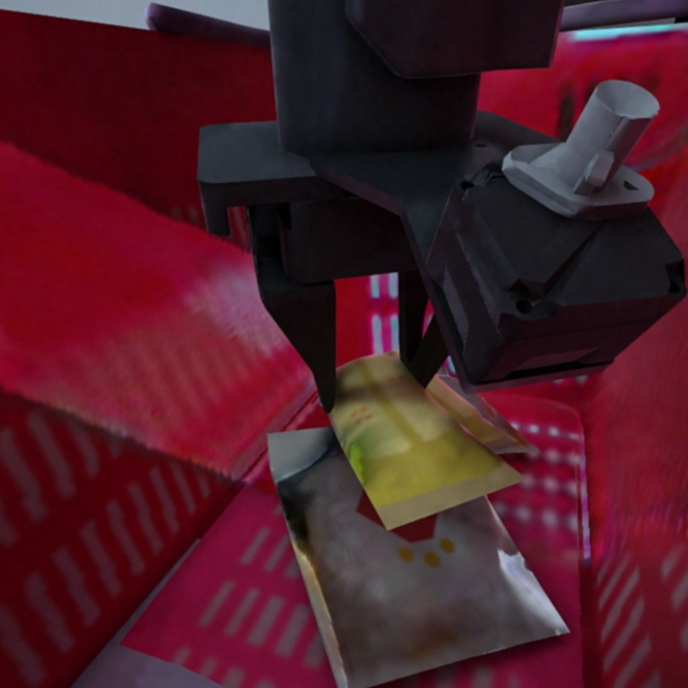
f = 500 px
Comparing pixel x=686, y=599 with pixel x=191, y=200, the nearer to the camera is pixel x=686, y=599.
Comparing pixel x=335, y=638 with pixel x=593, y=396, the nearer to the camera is pixel x=335, y=638.
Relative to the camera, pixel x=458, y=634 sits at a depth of 17 cm.
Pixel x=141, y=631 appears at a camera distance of 19 cm.
